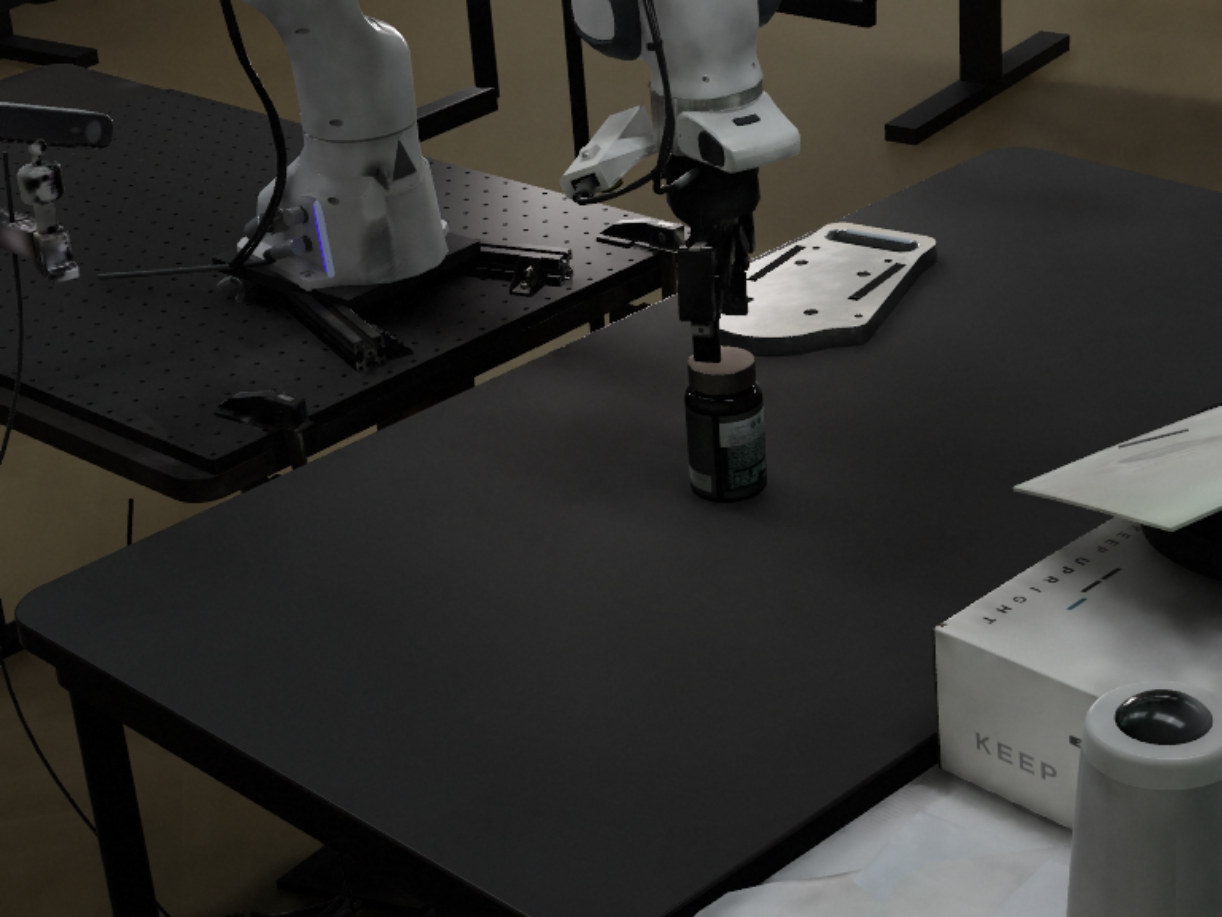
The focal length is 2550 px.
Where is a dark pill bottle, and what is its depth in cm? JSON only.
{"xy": [737, 435], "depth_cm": 206.3}
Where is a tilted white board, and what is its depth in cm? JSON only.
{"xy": [1189, 472], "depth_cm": 170.4}
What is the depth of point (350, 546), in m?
2.075
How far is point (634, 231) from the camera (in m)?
2.597
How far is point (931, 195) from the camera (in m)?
2.682
